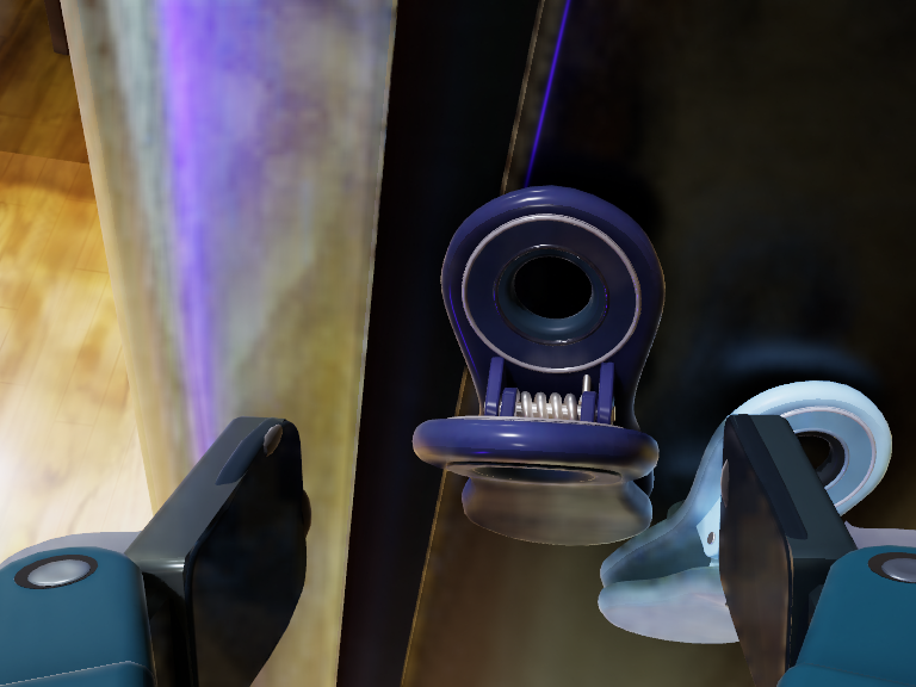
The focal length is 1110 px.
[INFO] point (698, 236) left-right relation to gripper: right
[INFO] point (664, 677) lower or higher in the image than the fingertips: lower
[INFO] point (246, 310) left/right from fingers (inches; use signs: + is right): -1.8
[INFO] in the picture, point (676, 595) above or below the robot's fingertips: below
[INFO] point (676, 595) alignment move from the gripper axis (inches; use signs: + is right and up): +1.0, -1.7
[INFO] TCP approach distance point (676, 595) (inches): 2.0
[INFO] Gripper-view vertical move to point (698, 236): up
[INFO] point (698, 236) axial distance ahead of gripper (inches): 1.5
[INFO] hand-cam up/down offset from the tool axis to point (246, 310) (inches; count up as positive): +0.3
